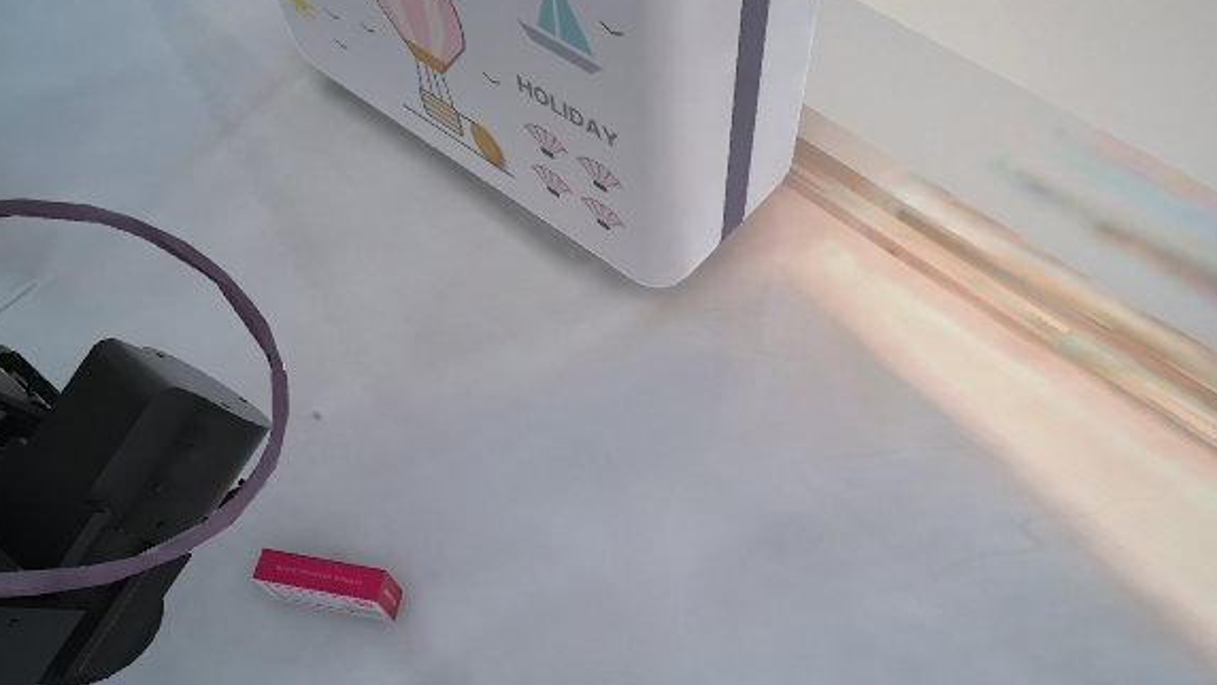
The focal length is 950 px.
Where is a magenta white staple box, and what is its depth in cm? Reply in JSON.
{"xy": [303, 581], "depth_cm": 47.5}
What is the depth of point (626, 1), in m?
0.389
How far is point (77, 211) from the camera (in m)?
0.344
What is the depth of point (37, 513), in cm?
33.5
